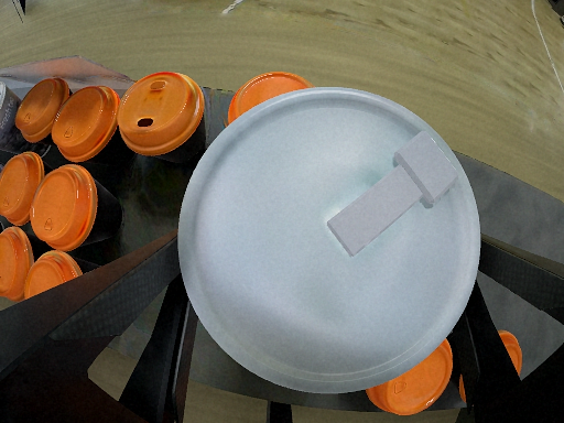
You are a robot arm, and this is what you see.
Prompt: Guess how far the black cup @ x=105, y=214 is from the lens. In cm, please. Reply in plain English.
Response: The depth is 24.1 centimetres.

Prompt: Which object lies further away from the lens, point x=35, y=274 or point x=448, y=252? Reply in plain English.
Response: Point x=35, y=274 is more distant.

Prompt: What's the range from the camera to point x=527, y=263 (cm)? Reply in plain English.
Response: Around 4.5 centimetres.

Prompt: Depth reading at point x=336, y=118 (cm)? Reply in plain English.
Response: Looks like 6.6 centimetres.

